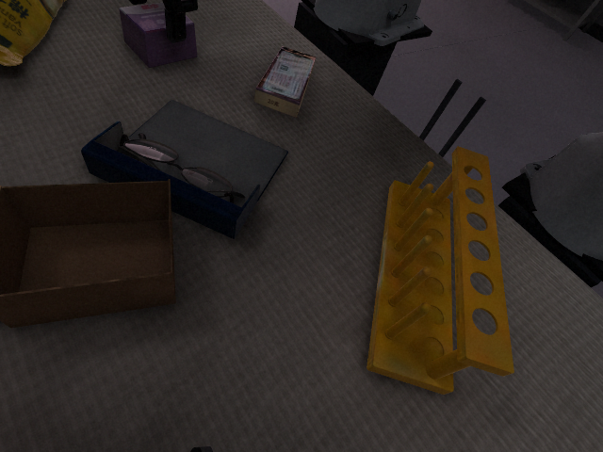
The yellow rack seen at (421, 341) and the eyeglasses seen at (142, 145) differ in depth, and the closer of them is the yellow rack.
The picture puts the brown cardboard box seen at (51, 237) at a depth of 0.296 m.
The straight-line distance between the eyeglasses seen at (142, 145) and the brown cardboard box seen at (51, 237) is 0.118 m.
